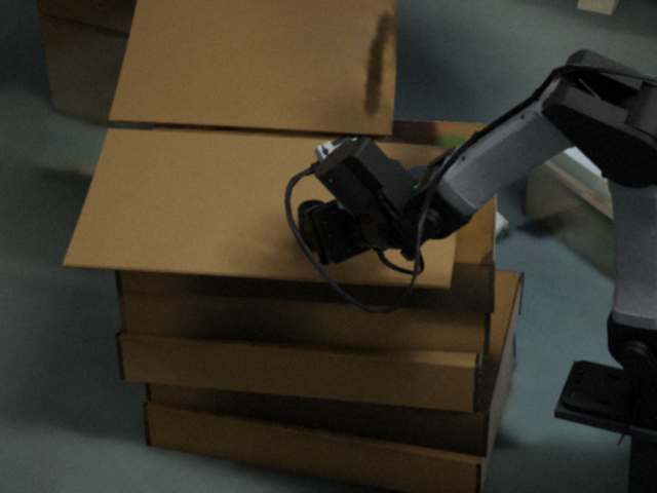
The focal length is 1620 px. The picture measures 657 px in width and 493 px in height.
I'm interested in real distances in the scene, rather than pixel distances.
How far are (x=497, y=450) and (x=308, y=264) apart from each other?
0.496 m

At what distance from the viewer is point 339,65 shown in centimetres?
227.2

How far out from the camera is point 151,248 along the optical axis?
6.445 feet

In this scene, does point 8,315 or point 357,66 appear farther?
point 8,315

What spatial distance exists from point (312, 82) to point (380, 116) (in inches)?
4.78

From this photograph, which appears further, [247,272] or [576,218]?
[576,218]

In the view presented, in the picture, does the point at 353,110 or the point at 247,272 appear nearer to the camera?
the point at 247,272

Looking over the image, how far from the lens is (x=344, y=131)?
215.9 cm

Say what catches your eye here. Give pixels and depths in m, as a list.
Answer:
- carton [434,384]: 2.077 m

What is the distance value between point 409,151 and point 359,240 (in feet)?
1.129

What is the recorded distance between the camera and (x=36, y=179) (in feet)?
9.142

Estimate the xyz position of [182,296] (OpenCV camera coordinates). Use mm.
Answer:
(-185, 63, 2053)

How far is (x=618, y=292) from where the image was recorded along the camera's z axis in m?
1.668

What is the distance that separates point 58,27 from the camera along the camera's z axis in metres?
2.831

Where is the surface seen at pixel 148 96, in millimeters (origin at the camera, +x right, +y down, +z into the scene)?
(-247, -206, 2226)

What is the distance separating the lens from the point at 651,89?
1.552 m

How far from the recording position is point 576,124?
4.987 ft

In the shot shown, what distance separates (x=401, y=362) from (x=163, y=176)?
15.22 inches
